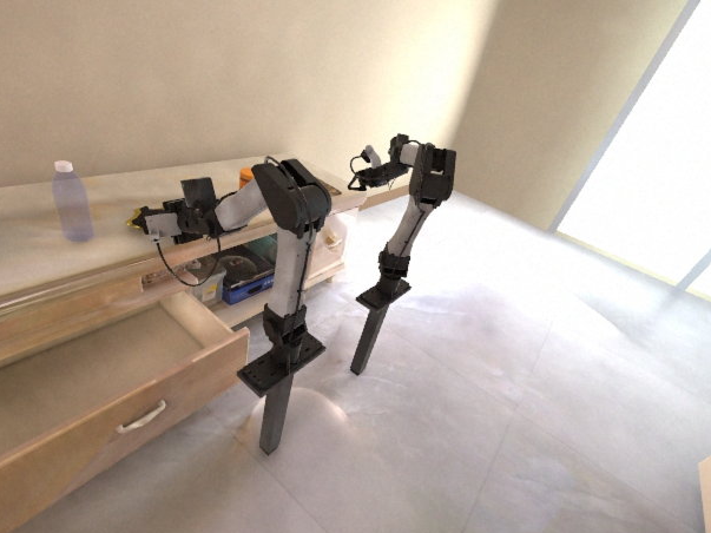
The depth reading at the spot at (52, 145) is 99cm.
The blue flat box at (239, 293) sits 129cm from the camera.
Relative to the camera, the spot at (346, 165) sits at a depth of 221cm.
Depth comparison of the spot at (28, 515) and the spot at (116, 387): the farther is the spot at (116, 387).
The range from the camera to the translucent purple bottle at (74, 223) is 79cm.
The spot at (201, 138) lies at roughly 136cm from the camera.
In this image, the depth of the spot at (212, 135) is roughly 139cm.
